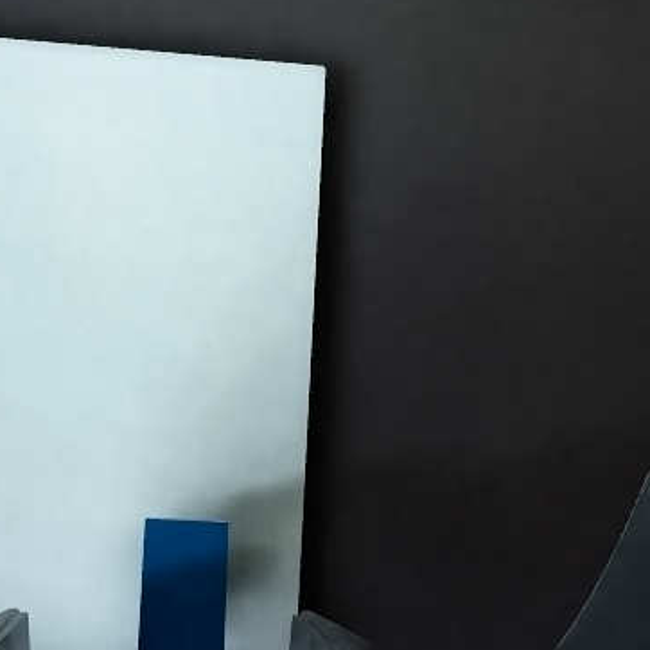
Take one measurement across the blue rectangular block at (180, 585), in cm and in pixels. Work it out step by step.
Real size ≈ 1.2 cm
Edge pixels: (142, 584), (226, 588)
Size in the image = √((226 − 142)² + (588 − 584)²) = 84 px
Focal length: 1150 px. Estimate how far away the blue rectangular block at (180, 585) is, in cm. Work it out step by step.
Distance from the camera = focal length × real size ÷ size in the image = 1150 × 1.2 ÷ 84 = 16.4 cm
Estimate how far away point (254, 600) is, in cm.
18.3
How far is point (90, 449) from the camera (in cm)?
18.8
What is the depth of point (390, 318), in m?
0.202
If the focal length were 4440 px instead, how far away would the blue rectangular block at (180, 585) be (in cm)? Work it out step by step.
Distance from the camera = focal length × real size ÷ size in the image = 4440 × 1.2 ÷ 84 = 63.4 cm
